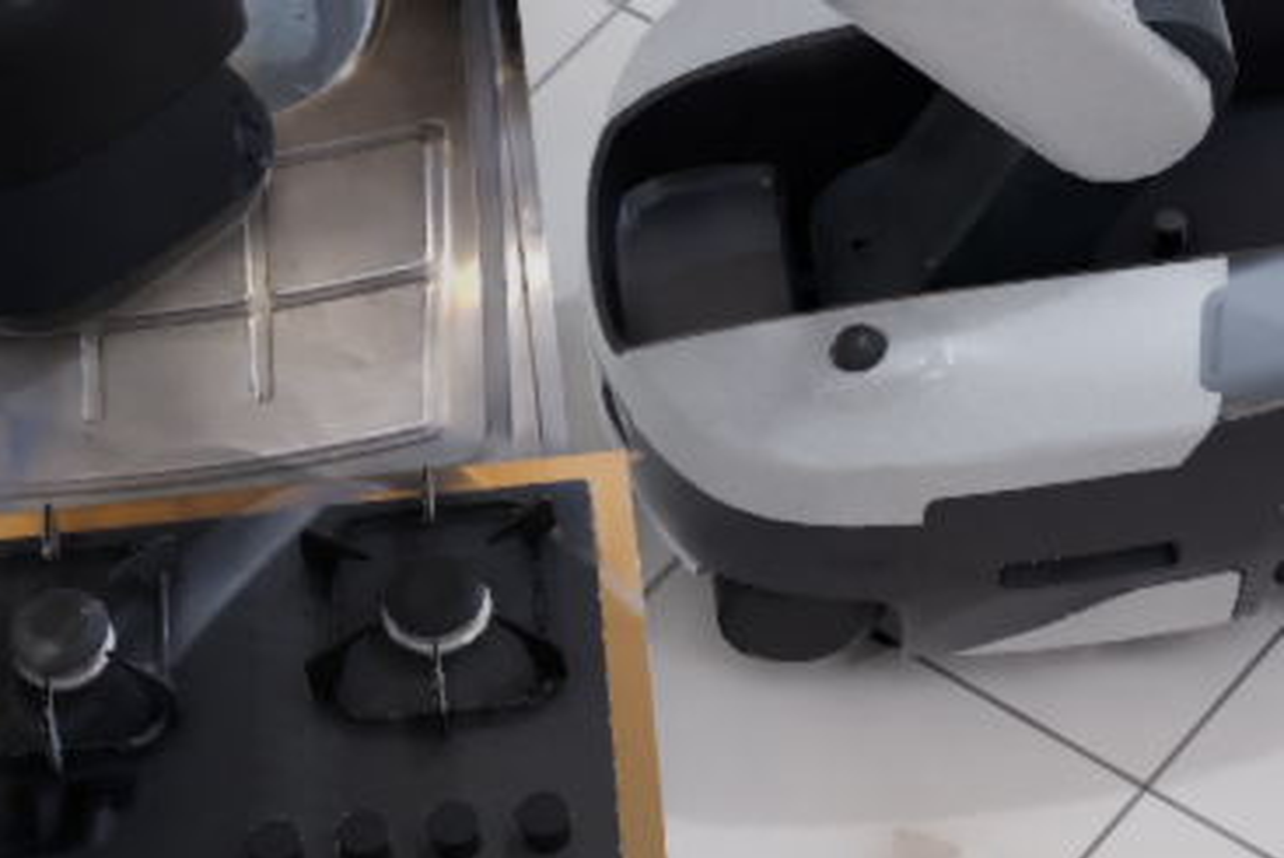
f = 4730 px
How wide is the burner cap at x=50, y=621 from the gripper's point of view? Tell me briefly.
0.06 metres wide.
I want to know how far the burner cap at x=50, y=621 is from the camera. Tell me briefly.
3.00 metres or so.
